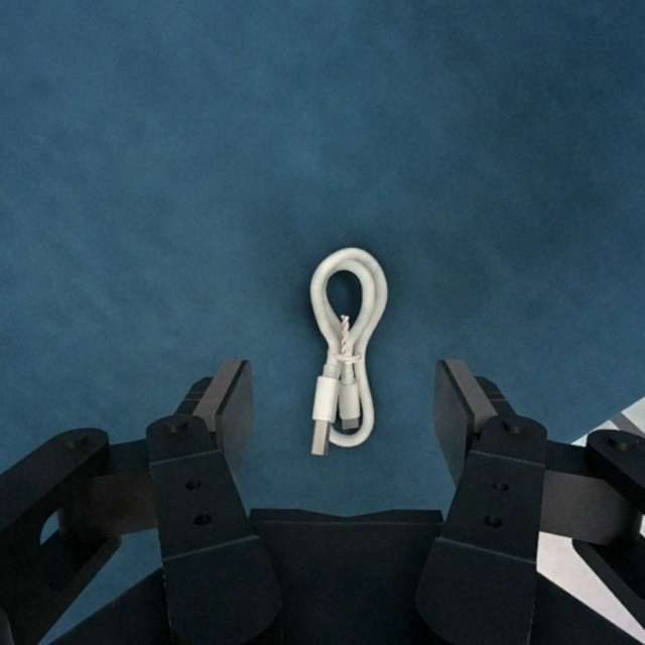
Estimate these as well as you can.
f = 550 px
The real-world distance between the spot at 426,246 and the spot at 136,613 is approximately 6in.
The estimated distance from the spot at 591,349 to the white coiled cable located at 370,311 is 4in.
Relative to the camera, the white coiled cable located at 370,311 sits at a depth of 7in.
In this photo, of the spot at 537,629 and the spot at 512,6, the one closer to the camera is the spot at 537,629.
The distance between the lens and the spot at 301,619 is 3in.
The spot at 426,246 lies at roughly 8in from the camera.
